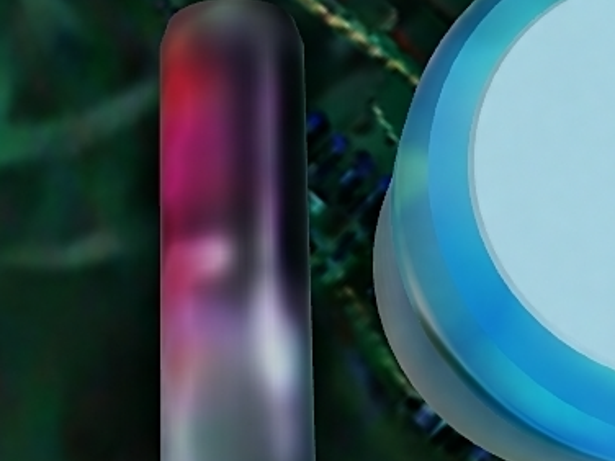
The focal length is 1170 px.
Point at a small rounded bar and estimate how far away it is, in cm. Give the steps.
Location: (236, 214)
Edge pixels: (160, 251), (309, 251)
Size in the image = 309 − 160 = 149 px
True size ≈ 1.8 cm
Depth = focal length × true size ÷ size in the image = 1170 × 1.8 ÷ 149 = 14.1 cm
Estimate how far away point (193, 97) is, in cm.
13.7
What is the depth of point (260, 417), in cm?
12.9
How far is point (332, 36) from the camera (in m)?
0.16
